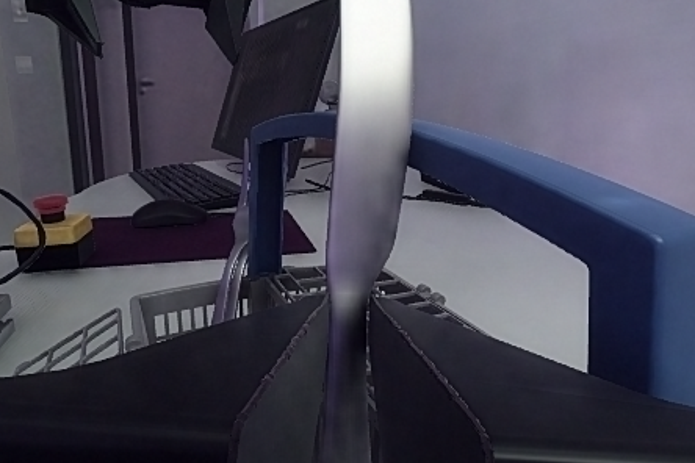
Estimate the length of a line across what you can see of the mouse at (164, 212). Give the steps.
Real span ≈ 11.7 cm
Edges: (131, 215), (204, 209)
Span in the image = √((204 - 131)² + (215 - 209)²) = 73 px
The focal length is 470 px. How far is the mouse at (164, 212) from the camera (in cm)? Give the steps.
Distance = focal length · real span / span in the image = 470 · 11.7 / 73 = 75.3 cm
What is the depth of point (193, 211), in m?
0.794
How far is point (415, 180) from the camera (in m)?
1.247
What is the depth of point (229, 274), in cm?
26.4
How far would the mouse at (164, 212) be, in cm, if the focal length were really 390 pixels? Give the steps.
Distance = focal length · real span / span in the image = 390 · 11.7 / 73 = 62.5 cm
